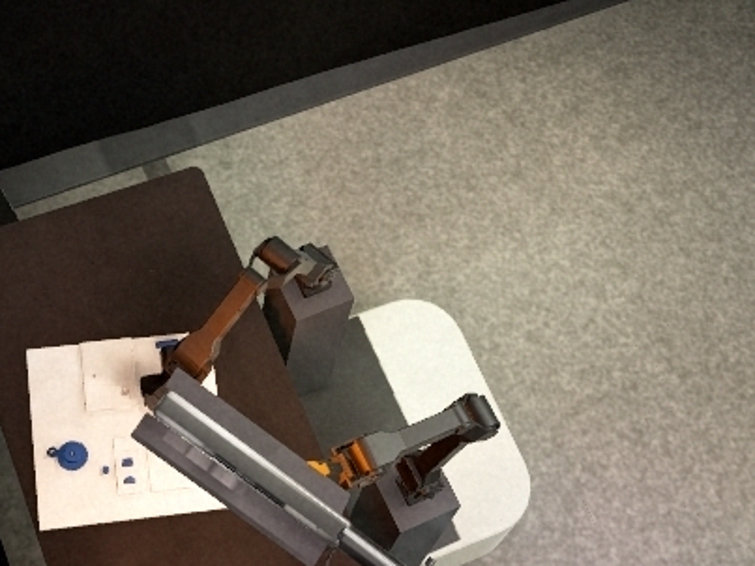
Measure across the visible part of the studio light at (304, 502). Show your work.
Real span ≈ 13.9 cm
Opposite edges: (275, 543), (324, 476)
Apparent span = √((324 - 275)² + (543 - 476)²) = 83 px
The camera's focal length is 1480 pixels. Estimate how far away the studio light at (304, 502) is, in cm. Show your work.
Depth = focal length × real span / apparent span = 1480 × 13.9 / 83 = 247.9 cm
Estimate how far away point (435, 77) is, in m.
4.499
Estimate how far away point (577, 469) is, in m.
3.973
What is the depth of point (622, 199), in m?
4.360
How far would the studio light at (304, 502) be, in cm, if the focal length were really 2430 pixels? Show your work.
Depth = focal length × real span / apparent span = 2430 × 13.9 / 83 = 407.0 cm
